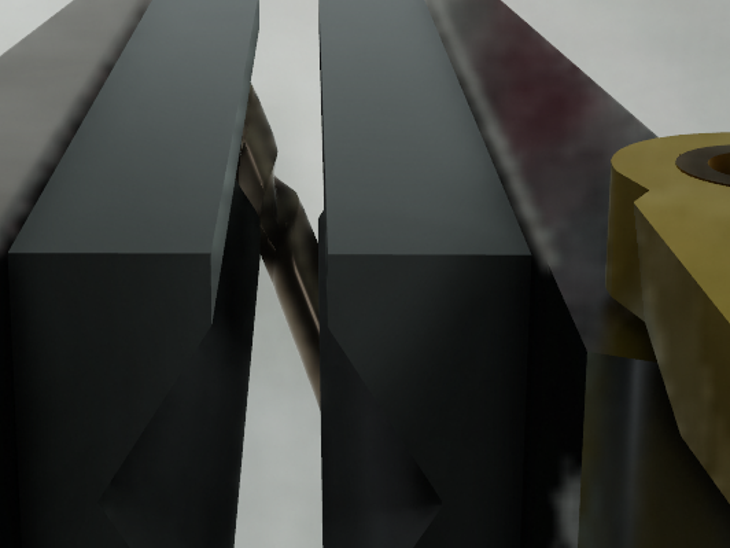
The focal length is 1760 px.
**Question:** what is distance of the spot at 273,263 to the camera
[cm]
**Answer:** 13.2 centimetres

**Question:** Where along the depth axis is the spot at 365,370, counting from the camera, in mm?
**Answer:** 66 millimetres

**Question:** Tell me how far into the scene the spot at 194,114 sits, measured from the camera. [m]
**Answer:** 0.088 metres

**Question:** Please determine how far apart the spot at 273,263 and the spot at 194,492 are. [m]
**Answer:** 0.053 metres

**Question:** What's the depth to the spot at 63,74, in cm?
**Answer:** 9.3 centimetres

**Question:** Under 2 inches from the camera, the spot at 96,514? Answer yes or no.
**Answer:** no

